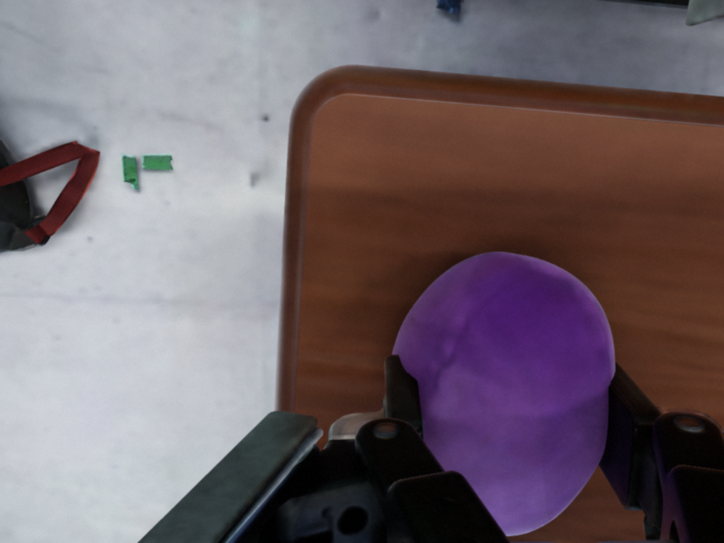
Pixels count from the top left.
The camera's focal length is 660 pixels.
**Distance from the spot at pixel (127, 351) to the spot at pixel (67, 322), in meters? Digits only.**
0.099

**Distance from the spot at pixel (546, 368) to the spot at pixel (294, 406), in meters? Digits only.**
0.090

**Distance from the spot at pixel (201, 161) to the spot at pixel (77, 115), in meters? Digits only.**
0.180

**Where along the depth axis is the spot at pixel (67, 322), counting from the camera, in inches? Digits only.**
39.9

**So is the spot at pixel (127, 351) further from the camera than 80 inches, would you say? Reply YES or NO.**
NO.

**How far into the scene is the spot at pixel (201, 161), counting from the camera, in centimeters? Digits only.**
94.2

